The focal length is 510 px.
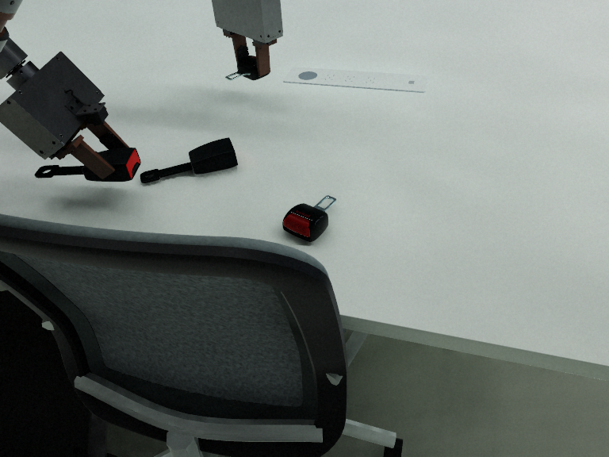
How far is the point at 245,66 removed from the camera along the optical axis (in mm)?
972

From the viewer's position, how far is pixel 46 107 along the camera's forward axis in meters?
0.67

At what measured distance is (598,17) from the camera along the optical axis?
4.069 feet

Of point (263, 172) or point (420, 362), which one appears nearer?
point (263, 172)

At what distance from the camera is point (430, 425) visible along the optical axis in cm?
126.2

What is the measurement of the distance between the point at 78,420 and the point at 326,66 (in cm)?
86.1

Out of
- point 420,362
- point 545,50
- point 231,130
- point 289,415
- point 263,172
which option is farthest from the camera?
point 420,362

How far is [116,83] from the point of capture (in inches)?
44.37

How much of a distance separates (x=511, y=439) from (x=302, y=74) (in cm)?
98.1

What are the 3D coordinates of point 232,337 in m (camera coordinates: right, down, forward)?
(-0.094, 0.142, 0.668)

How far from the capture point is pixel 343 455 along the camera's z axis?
1221mm

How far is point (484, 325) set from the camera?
1.889 ft

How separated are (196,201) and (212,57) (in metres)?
0.56

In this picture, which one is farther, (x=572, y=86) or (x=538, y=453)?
(x=538, y=453)

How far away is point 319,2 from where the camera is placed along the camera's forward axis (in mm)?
1455

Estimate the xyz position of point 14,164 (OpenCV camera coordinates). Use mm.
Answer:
(-509, -112, 898)

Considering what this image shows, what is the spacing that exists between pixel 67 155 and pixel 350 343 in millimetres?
604
